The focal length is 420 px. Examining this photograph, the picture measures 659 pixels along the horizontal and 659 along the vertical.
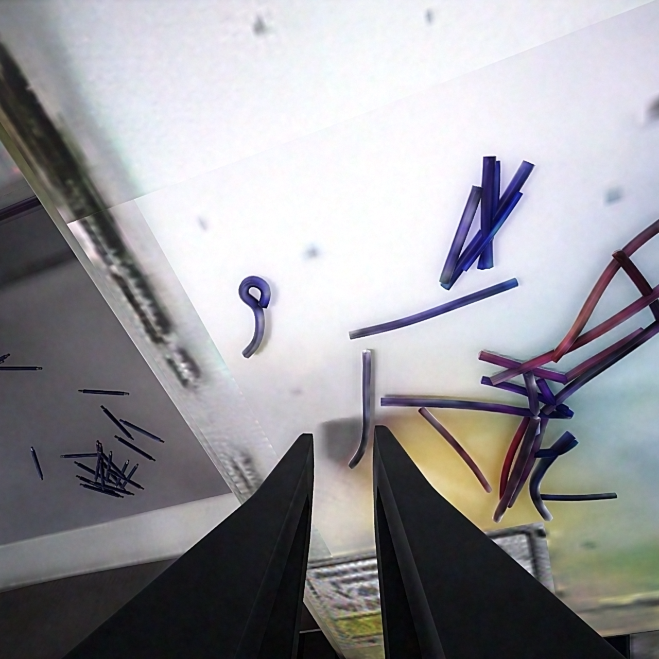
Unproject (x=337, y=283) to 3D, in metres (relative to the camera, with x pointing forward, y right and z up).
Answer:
(0.096, 0.002, 0.010)

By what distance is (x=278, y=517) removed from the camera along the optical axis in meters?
0.07

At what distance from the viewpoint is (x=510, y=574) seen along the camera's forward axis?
5.2 cm

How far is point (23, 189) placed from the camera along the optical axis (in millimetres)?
109

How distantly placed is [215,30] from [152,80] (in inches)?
0.59

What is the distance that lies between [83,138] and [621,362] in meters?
0.13

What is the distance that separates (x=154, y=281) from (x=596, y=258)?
0.324 ft

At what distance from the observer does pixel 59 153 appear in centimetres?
8.5

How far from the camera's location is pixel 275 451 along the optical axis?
122 millimetres

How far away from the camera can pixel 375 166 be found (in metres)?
0.08

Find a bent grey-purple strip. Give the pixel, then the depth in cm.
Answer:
(366, 428), 11.2 cm

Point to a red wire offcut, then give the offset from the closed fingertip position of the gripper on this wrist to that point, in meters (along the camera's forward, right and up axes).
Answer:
(577,325), offset (-0.017, 0.052, 0.032)

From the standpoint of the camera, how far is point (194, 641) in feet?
0.15

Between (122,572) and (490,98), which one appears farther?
(122,572)

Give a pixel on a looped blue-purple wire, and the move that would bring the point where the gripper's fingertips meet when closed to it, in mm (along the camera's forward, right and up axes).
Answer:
(261,323), offset (-14, -20, 33)

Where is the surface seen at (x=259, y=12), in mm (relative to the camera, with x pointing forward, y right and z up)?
(72, -12, 55)

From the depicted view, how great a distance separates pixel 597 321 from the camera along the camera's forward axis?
0.10 metres

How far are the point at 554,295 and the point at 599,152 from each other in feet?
0.10

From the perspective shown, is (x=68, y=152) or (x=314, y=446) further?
(x=314, y=446)

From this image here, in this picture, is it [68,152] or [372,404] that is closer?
[68,152]

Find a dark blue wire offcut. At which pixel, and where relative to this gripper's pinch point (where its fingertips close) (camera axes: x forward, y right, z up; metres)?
(485, 223), offset (-0.027, 0.028, 0.053)
